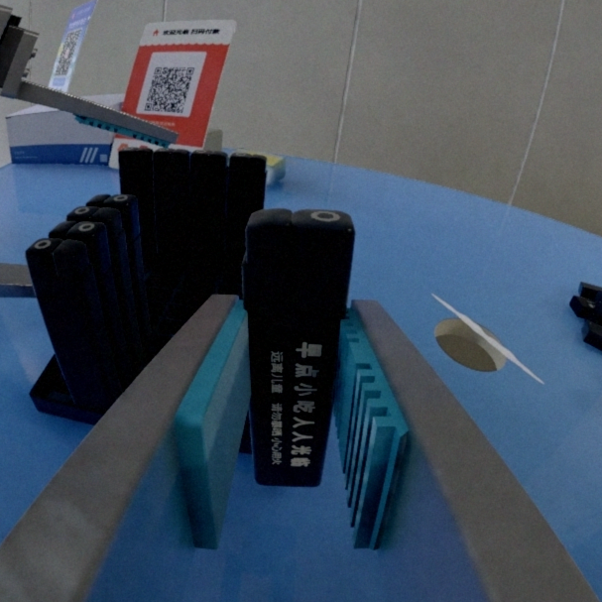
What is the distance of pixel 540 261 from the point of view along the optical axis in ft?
1.14

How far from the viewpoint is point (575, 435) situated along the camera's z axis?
166 mm

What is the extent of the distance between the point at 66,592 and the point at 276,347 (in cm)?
6.3

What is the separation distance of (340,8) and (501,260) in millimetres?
603

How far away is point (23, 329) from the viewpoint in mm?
177

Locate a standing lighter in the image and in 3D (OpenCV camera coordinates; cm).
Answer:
[205,217], at (-5.2, -4.6, 20.7)

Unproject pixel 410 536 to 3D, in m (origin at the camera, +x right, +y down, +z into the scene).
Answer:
(0.011, 0.023, 0.032)

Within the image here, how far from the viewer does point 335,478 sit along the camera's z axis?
0.14 m

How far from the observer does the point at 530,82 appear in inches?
24.19

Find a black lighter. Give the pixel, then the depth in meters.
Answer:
(284, 372), 0.080 meters

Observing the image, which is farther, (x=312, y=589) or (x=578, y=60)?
(x=578, y=60)

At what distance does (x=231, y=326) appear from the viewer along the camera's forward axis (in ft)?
0.21

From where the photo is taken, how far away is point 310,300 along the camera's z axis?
0.07 meters

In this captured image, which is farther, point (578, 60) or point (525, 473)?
point (578, 60)

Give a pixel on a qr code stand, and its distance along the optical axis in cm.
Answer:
(63, 76), 36.9 cm

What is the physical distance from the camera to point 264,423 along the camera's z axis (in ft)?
0.29

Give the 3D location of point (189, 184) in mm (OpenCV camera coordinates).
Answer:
(-59, -62, 197)

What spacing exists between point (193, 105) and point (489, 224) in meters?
0.35

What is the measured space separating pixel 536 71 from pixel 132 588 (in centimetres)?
90.2
